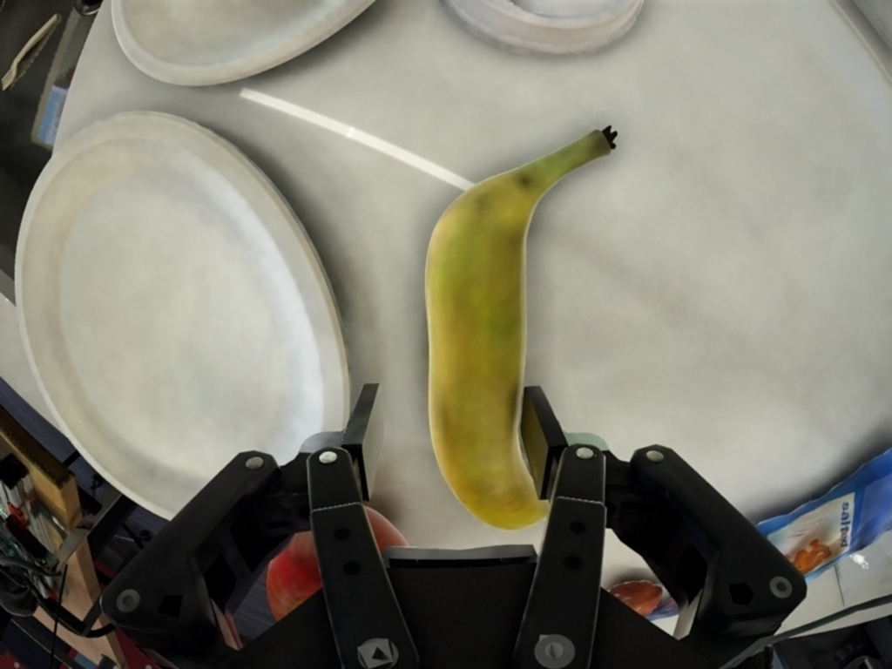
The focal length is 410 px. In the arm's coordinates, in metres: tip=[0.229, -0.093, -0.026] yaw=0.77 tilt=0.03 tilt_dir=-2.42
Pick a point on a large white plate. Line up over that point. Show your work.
Large white plate: pixel (126, 339)
Going straight down, the gripper lands at: (454, 375)
Gap right in the picture ≈ -0.171 m
Gap up in the picture ≈ 0.015 m
Picture right, in the arm's axes = (cos(yaw), sin(yaw)) = (cos(0.77), sin(0.77)) = (0.718, 0.696)
Picture up, in the arm's axes = (-sin(yaw), cos(yaw)) = (-0.696, 0.718)
Move = gap right * picture right + gap up * picture up = -0.171 * (0.718, 0.696) + 0.015 * (-0.696, 0.718) = (-0.133, -0.108) m
New position = tip + move = (0.229, -0.093) + (-0.133, -0.108) = (0.096, -0.201) m
Distance to move = sqrt((-0.133)^2 + (-0.108)^2) = 0.171 m
Lined up to begin with (within 0.02 m)? 0.171 >= 0.02, so no
